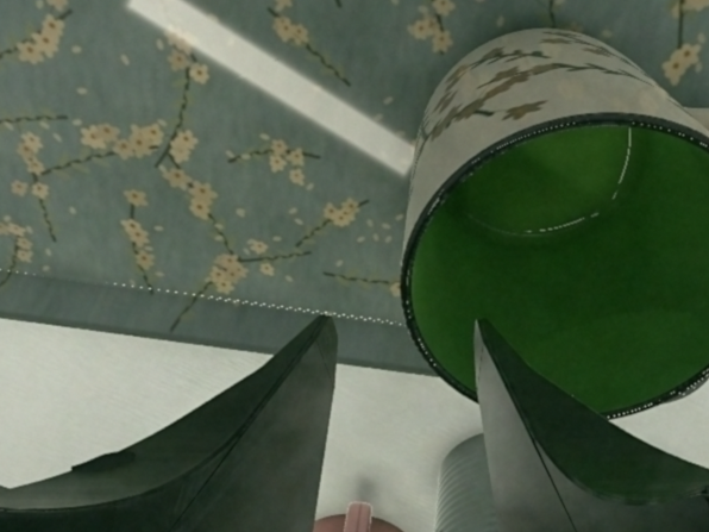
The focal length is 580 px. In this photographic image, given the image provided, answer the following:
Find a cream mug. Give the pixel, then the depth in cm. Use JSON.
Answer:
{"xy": [594, 216], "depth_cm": 25.2}

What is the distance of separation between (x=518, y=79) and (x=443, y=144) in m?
0.029

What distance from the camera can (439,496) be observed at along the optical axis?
0.348 m

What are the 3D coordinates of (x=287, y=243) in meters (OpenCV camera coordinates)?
(-0.031, -0.011, 0.295)

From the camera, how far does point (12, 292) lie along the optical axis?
322mm

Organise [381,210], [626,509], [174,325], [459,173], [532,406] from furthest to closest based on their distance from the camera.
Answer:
[174,325], [381,210], [459,173], [532,406], [626,509]

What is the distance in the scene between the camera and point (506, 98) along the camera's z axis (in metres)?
0.152

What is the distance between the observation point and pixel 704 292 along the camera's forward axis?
6.70 inches

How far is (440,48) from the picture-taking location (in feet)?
0.766

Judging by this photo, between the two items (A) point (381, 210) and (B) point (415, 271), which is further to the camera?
(A) point (381, 210)

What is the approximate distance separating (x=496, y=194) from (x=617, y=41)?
80mm

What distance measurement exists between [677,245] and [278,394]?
15.9 centimetres

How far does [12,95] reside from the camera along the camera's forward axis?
0.273m

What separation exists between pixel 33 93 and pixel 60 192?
0.154ft

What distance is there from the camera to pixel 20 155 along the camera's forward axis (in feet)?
0.947

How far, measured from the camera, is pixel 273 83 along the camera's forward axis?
0.252 metres

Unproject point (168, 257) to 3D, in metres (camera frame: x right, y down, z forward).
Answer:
(-0.091, -0.005, 0.309)
